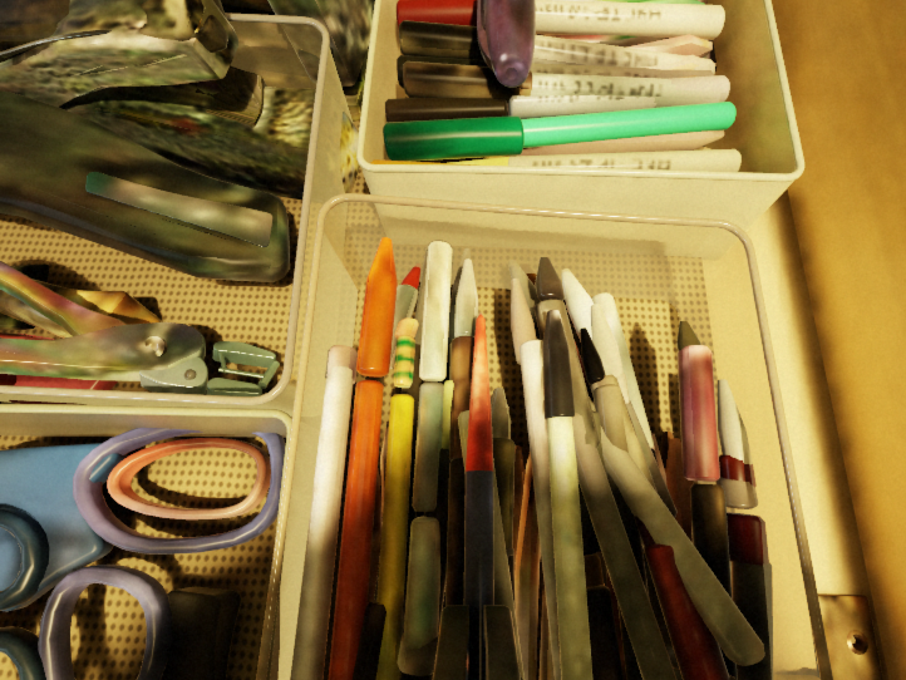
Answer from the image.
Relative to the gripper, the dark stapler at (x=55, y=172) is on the left.
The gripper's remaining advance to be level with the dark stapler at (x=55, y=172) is 2.3 in.
